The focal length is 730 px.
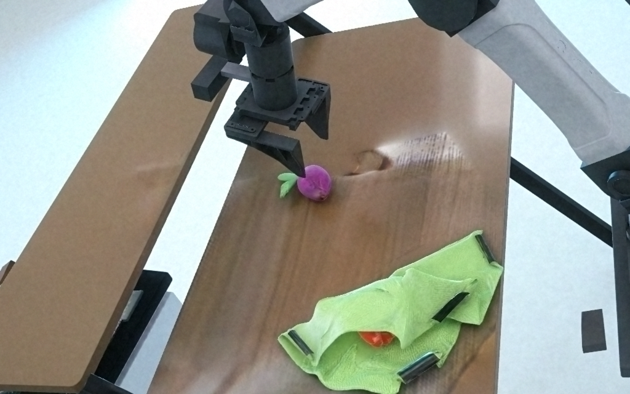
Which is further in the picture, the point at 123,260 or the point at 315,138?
the point at 315,138

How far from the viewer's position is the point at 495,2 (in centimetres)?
65.5

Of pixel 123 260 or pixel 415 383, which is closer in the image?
pixel 415 383

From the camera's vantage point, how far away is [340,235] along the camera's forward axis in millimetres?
1007

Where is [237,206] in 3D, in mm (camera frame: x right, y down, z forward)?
(-121, 15, 1131)

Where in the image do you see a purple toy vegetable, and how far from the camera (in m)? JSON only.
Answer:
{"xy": [312, 184], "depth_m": 1.042}

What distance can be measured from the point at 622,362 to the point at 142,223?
0.627m

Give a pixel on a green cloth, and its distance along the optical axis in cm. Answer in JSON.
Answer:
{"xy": [424, 330], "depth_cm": 81.8}

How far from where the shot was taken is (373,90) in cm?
122.0

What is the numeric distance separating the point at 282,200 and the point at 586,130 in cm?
50.4

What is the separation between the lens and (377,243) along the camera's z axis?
3.190 ft

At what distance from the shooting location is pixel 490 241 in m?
0.907

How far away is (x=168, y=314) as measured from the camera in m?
1.301

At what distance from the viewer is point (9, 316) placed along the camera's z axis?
0.967 meters

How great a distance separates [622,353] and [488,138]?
364mm

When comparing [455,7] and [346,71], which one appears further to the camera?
[346,71]

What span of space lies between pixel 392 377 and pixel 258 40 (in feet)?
1.343

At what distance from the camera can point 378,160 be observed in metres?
1.090

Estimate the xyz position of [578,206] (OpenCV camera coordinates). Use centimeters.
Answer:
(57.7, 2.1, 160.0)
